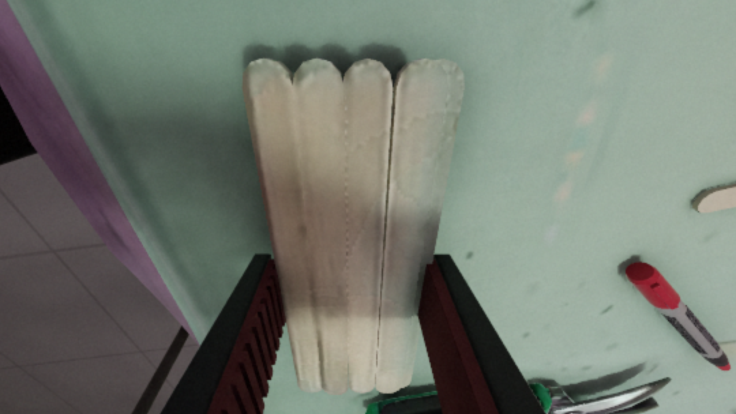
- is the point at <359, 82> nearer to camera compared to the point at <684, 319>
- yep
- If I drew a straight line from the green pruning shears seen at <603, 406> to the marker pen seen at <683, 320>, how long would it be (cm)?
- about 7.5 centimeters
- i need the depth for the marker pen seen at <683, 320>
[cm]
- about 13.3 centimeters
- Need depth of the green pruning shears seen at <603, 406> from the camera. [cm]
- about 16.7 centimeters
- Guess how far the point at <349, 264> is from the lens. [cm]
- about 7.5 centimeters
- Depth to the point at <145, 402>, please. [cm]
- about 44.1 centimeters
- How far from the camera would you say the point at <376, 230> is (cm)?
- about 7.0 centimeters
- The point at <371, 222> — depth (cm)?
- about 6.9 centimeters
